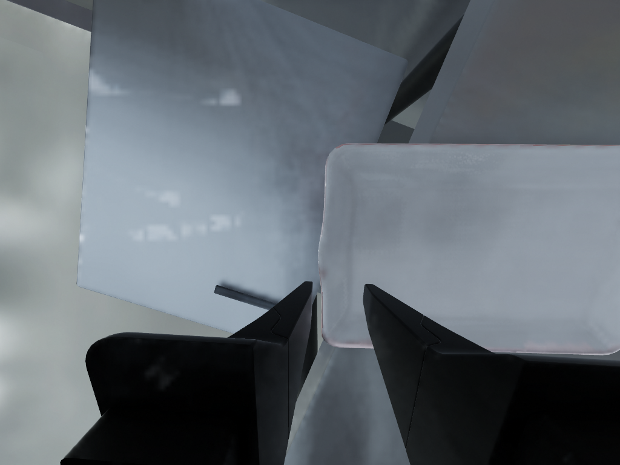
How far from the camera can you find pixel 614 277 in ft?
0.450

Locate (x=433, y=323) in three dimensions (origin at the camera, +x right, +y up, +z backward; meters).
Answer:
(0.038, -0.028, -0.065)

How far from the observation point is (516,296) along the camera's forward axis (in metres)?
0.145

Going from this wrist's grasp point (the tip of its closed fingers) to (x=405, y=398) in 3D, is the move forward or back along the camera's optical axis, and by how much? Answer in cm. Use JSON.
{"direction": "back", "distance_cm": 4.4}

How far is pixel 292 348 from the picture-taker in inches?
2.39

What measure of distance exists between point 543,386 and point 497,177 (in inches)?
5.21

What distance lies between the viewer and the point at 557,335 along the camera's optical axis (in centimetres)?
14.7

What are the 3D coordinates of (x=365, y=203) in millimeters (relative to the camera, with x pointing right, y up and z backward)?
(35, 19, -132)

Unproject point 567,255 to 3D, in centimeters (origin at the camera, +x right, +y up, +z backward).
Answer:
(16.9, -1.5, -13.7)

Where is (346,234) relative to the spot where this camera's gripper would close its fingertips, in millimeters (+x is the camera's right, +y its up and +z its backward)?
(9, 30, -28)

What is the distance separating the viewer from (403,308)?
7.5 cm

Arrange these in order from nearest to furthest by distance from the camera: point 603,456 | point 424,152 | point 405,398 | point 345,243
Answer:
point 603,456 < point 405,398 < point 424,152 < point 345,243

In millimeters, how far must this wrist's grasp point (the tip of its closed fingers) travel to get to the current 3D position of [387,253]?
53

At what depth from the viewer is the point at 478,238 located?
136 mm

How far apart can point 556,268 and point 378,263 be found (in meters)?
0.118

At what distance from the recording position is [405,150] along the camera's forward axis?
114 millimetres

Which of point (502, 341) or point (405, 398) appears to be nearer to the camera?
point (405, 398)

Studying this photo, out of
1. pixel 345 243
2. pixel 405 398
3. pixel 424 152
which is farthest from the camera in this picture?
pixel 345 243

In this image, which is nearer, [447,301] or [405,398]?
[405,398]

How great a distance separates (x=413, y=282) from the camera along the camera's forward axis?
14.5cm

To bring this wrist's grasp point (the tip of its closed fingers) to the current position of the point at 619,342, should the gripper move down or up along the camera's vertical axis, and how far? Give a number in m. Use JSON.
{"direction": "down", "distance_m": 0.044}

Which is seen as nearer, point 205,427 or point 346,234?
point 205,427

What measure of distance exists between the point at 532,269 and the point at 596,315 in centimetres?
5.9

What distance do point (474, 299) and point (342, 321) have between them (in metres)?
0.093

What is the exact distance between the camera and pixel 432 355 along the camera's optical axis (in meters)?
0.051

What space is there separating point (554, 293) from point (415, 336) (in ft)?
0.540

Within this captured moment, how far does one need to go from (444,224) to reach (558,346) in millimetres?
120
